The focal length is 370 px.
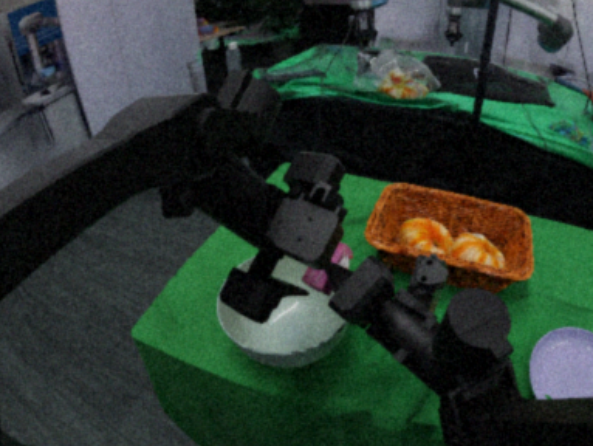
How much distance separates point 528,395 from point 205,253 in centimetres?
65.2

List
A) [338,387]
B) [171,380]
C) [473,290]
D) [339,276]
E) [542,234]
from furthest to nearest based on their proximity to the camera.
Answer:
1. [542,234]
2. [171,380]
3. [338,387]
4. [339,276]
5. [473,290]

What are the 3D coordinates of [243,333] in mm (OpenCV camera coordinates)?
(-83, 168, 548)

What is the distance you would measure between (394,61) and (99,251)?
5.994 feet

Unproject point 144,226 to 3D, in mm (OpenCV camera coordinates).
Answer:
(-907, 5, 2100)

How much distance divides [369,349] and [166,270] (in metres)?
1.46

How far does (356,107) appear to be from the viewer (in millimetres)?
1126

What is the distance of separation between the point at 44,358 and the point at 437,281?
1800 mm

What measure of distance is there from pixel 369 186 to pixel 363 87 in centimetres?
40.0

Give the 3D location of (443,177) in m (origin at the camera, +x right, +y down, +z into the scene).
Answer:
(0.469, -0.156, 1.127)

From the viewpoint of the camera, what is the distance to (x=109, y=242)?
6.659 feet

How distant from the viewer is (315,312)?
1.934 feet

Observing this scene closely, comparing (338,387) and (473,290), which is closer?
(473,290)

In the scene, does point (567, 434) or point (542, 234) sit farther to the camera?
point (542, 234)

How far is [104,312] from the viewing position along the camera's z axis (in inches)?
62.81

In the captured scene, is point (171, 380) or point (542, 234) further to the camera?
point (542, 234)

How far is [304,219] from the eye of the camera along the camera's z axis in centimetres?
32.3

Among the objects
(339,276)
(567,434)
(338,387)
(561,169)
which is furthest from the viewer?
(561,169)

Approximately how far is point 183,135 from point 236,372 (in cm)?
41.2

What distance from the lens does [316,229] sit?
1.036 ft

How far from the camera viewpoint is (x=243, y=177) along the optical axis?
12.13 inches

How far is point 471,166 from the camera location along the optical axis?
41.78 inches

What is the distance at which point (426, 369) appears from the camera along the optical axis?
0.32 m
